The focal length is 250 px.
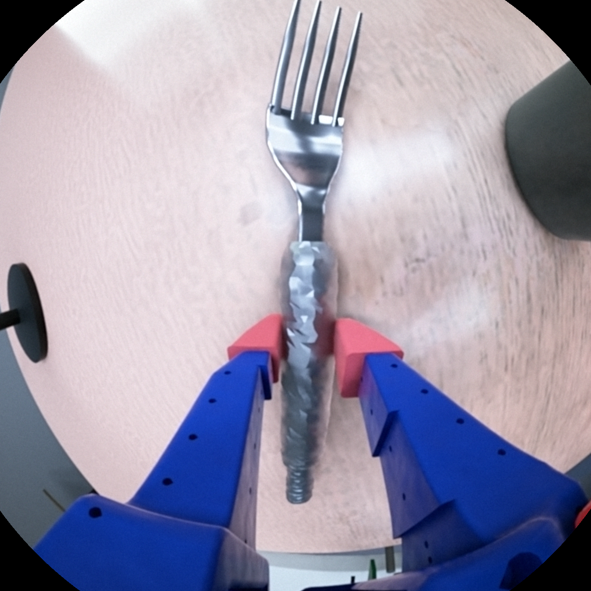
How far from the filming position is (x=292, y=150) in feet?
0.23

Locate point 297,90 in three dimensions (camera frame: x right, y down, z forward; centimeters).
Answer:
(0.1, -6.5, 6.1)

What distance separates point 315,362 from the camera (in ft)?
0.24

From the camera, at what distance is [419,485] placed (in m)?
0.03

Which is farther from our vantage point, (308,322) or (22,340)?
(22,340)

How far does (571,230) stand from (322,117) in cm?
10.7

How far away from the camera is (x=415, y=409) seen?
1.49 inches

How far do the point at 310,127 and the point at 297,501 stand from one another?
160 mm

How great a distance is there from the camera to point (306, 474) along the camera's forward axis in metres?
0.09

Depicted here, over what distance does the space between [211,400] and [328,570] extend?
0.28 m

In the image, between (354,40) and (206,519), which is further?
(354,40)

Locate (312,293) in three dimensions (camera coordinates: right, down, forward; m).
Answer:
(0.005, -0.001, 0.069)

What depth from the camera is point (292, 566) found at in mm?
150

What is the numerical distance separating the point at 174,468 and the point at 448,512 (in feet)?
0.13

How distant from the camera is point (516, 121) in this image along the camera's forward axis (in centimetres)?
5.4

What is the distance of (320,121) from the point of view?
0.07m

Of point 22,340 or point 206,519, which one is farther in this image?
point 22,340
